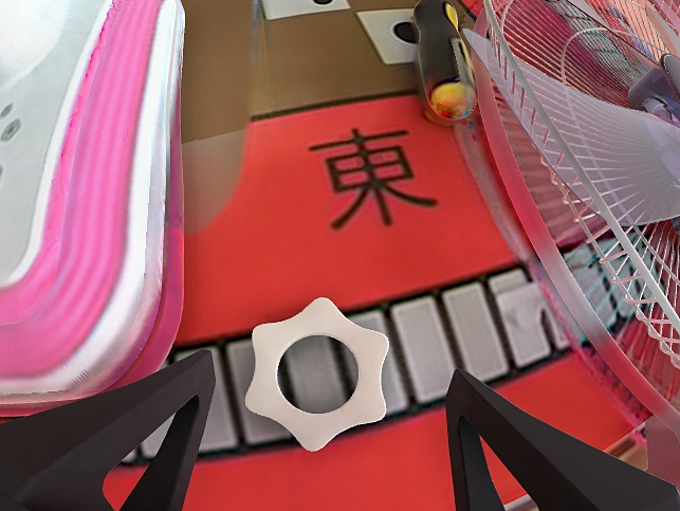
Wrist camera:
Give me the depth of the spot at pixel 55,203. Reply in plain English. 0.113 m.
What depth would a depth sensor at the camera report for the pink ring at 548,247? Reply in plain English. It's roughly 0.151 m from the lens.
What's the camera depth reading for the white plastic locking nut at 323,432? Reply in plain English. About 0.124 m.
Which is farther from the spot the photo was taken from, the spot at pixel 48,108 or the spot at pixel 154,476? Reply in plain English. The more distant is the spot at pixel 48,108.
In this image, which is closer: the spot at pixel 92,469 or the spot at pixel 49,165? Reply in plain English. The spot at pixel 92,469 is in front.
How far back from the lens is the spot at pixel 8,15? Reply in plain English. About 0.125 m.
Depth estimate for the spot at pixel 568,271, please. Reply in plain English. The spot at pixel 568,271 sits about 0.149 m away.
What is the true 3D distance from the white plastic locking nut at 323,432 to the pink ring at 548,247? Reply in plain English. I get 0.122 m.
